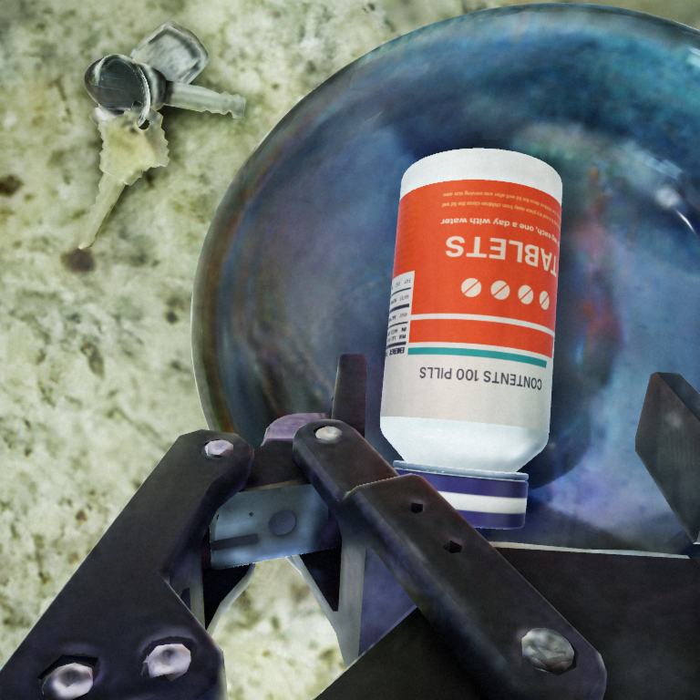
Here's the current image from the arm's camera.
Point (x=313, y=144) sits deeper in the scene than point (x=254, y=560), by 0.091 m.
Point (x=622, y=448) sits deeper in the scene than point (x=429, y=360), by 0.040 m.
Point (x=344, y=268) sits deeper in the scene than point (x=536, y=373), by 0.050 m.
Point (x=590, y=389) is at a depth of 0.234 m.
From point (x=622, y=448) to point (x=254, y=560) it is 0.154 m.
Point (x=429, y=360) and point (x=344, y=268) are 0.064 m apart.
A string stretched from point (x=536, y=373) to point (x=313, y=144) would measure 0.095 m.
